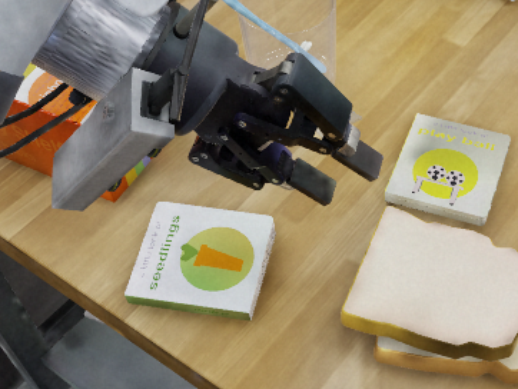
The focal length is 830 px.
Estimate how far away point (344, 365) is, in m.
0.630
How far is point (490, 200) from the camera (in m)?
0.711
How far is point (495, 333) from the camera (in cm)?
60.3
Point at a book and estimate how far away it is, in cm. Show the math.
Location: (442, 179)
Opposite edges: (399, 155), (497, 181)
Size in the image = √((497 − 399)² + (181 − 155)²) = 101 px
Actual size ≈ 9.0 cm
Depth = focal length × actual size / size in the image = 830 × 9.0 / 101 = 74.0 cm
